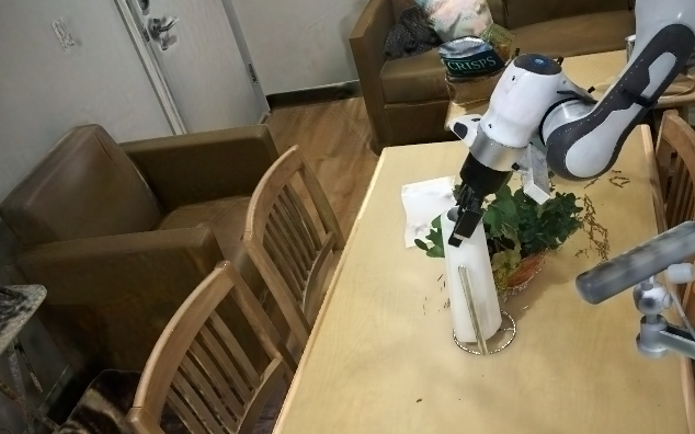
<question>Distance of the dining chair near (146,400) from the lens? No need to be exact.</question>
<answer>~1.4 metres</answer>
<question>Which is closer: the spot at pixel (361,429), the spot at pixel (264,160)?</question>
<answer>The spot at pixel (361,429)</answer>
<question>Could you estimate how far the potted plant near (528,240) is from the camera? No need to be exact.</question>
<answer>~1.3 metres</answer>
<question>The spot at pixel (365,427) or the spot at pixel (76,338), which one's closer?</question>
<answer>The spot at pixel (365,427)</answer>
<question>camera to the spot at pixel (458,366) distance pls
No need to be exact.</question>
<answer>~1.3 metres</answer>
<question>What's the distance between the dining chair near (146,400) and the potted plant near (528,240)? No need to be exact.</question>
<answer>~0.8 metres</answer>
<question>Could you estimate how far the spot at pixel (7,214) is from the camera? No need to be exact.</question>
<answer>~2.3 metres</answer>
